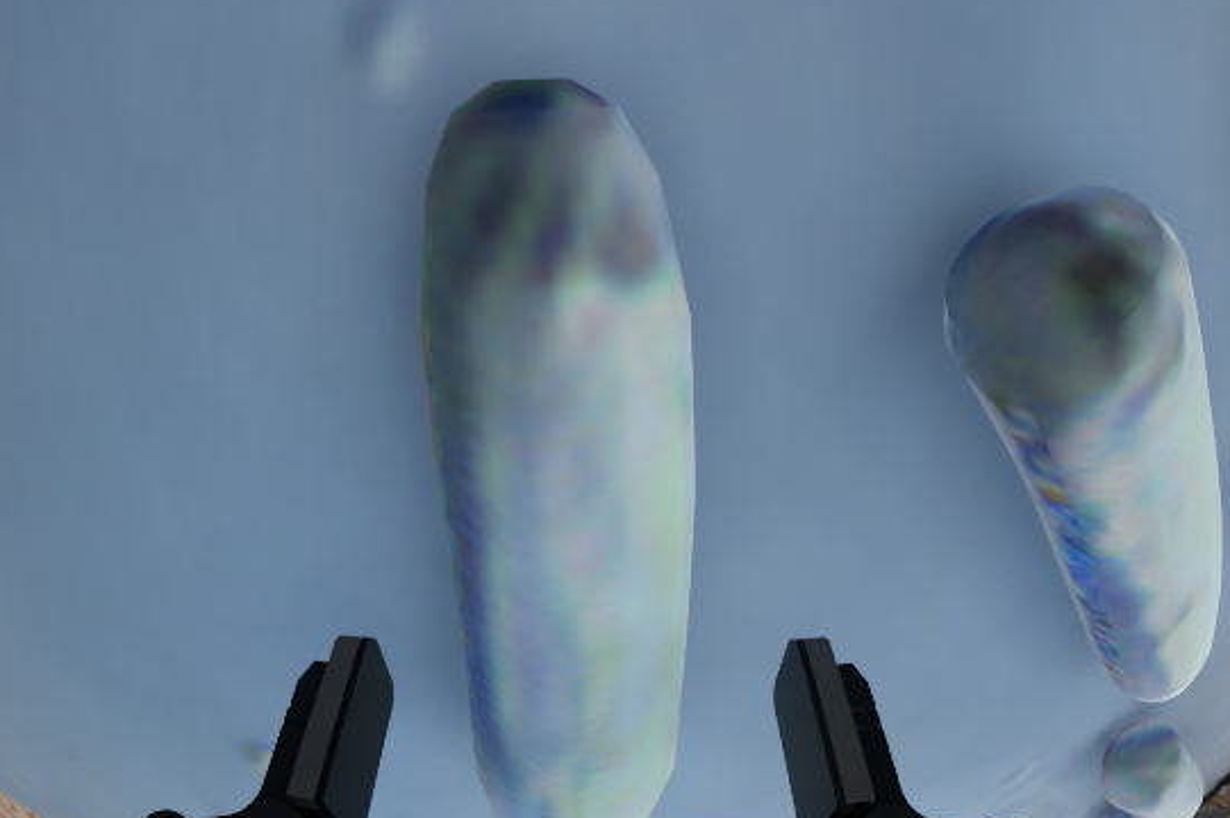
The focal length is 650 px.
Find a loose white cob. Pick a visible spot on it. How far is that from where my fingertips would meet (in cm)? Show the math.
Where the fingertips would meet: pixel (582, 655), depth ≈ 12.5 cm
Loose white cob: pixel (558, 416), depth ≈ 8.1 cm
Forward = object depth − fingertip depth = 8.1 − 12.5 = -4.4 cm
Right of the fingertips ≈ -0.2 cm
Down from the fingertips ≈ -4.7 cm
Distance = √(forward² + right² + down²) = √((-4.4)² + (-0.2)² + (-4.7)²) = 6.4 cm
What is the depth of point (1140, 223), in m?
0.069
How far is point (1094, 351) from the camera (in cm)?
6.9
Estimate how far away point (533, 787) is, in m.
0.124
